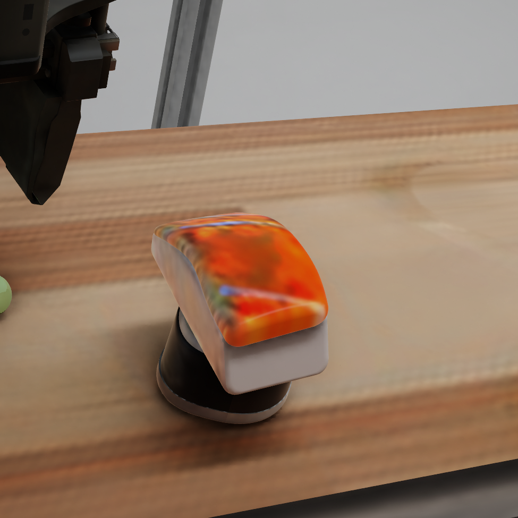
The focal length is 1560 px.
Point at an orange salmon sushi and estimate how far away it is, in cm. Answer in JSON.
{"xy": [272, 288], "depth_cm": 40.0}
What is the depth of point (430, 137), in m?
0.569
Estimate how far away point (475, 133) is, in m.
0.578
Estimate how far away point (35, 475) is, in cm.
40.0
